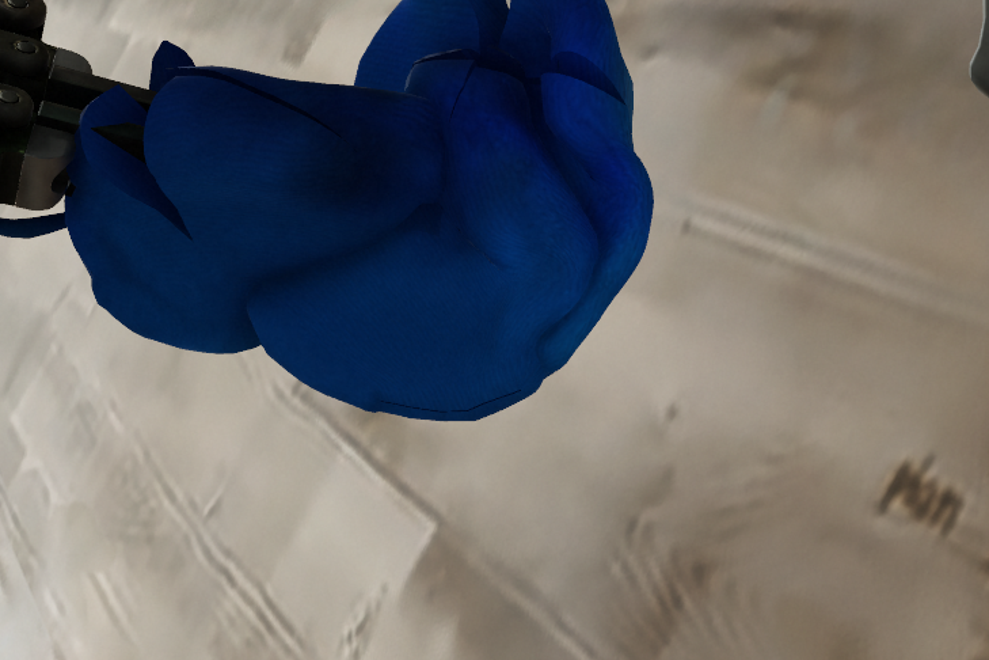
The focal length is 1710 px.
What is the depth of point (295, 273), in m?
0.431
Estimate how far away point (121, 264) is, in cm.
42.8
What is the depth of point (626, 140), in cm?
40.3
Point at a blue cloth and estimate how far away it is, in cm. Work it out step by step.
Pixel: (501, 171)
Edges: (97, 303), (632, 129)
Span in the image = sqrt((632 - 97)^2 + (303 - 129)^2) = 563 px
Physical span: about 14.1 cm
Depth = focal length * physical span / span in the image = 1710 * 14.1 / 563 = 42.8 cm
